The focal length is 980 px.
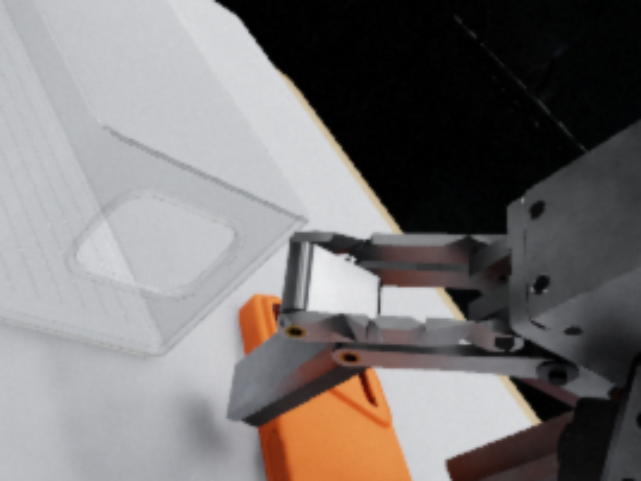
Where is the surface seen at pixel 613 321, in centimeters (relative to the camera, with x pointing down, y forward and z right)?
(1.9, 24.2, 6.7)

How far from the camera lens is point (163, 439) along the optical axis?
0.305 meters

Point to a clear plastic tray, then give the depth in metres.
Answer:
(44, 29), 0.266 metres

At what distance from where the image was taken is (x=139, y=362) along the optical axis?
32.6cm

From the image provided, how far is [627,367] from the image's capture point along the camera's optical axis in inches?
10.12

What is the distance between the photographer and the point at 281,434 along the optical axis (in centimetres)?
34.2

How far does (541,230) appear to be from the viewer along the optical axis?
255 mm

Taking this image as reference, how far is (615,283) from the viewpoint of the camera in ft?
0.752

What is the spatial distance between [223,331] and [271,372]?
8.4cm

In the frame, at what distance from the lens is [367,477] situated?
0.366 meters

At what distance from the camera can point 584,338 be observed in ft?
0.816

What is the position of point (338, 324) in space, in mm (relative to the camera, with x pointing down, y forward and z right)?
(22, 267, 4)
